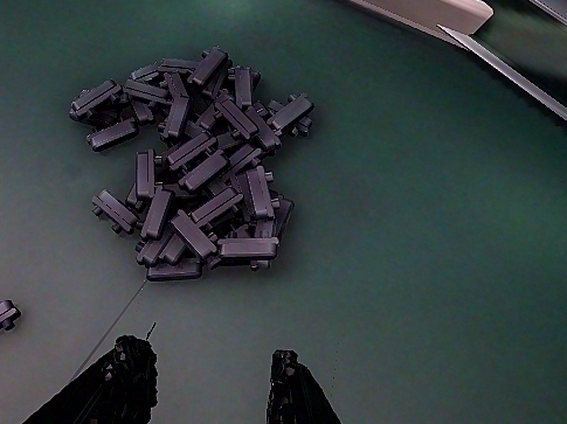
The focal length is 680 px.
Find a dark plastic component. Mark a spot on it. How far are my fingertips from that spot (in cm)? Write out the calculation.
Where the fingertips would meet: at (210, 383), depth ≈ 9.6 cm
Dark plastic component: at (257, 244), depth ≈ 14.9 cm
Ahead = object depth − fingertip depth = 14.9 − 9.6 = 5.3 cm
Right of the fingertips ≈ 0.7 cm
Down from the fingertips ≈ -1.3 cm
Straight-line distance = √(ahead² + right² + down²) = √(5.3² + 0.7² + (-1.3)²) = 5.5 cm
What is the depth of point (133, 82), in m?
0.18
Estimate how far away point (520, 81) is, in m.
0.17
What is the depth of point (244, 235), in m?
0.15
